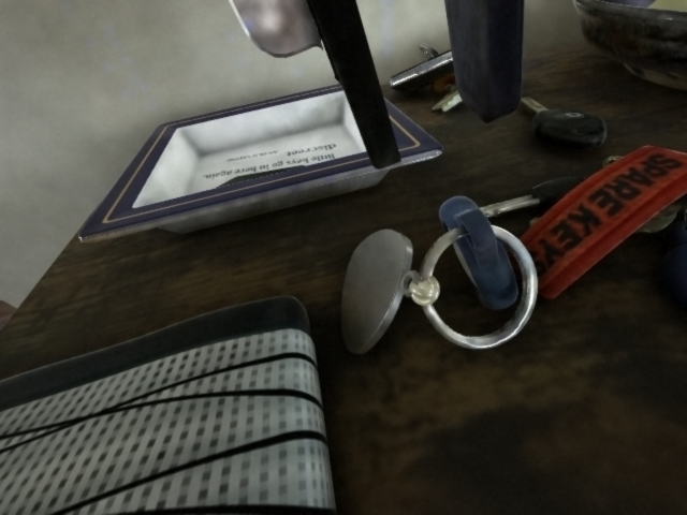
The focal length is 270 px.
Checking pixel 24,347 against the black car key near 572,132, the farther from the camera turns out to be the black car key near 572,132.
Of the keychain near 363,311 and pixel 78,306, the one nearer the lens is the keychain near 363,311.
Between pixel 194,86 and pixel 507,191, the nearer to the camera turns out to be pixel 507,191.
Depth-wise, pixel 426,219 exceeds pixel 312,297 by 2 centimeters.
